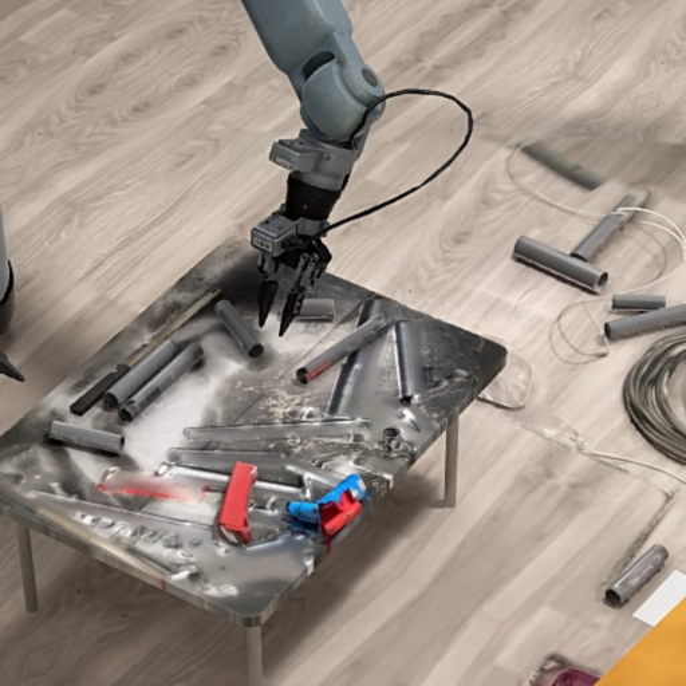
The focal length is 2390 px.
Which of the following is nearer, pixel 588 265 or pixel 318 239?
pixel 318 239

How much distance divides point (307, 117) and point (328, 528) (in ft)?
1.658

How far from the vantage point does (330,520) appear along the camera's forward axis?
2769 millimetres

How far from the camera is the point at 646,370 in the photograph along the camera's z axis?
337.0 cm

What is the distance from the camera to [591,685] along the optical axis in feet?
9.502

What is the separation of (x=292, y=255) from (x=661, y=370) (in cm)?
68.6

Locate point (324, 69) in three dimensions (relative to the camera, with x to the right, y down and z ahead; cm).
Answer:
(-2.2, -33.0, 287.1)

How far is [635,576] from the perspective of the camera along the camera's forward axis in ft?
9.964

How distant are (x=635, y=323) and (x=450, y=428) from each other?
1.559 ft

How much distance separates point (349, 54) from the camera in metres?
2.878

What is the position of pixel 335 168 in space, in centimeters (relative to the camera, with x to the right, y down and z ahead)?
(-0.9, -21.1, 288.6)

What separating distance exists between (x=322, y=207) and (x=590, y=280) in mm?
726

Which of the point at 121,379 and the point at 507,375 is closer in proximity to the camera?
the point at 121,379

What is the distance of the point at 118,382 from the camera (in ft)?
9.703

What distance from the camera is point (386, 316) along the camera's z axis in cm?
306.2

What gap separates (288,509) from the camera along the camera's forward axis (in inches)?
109.84

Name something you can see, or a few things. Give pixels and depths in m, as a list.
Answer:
- short gray pipe (645,300): 3.479 m
- long thin strip (97,395): 2.959 m
- blue pipe fitting (345,511): 2.781 m
- gray tee pipe (594,241): 3.580 m
- red angular handle (237,529): 2.759 m

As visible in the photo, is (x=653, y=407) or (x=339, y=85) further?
(x=653, y=407)
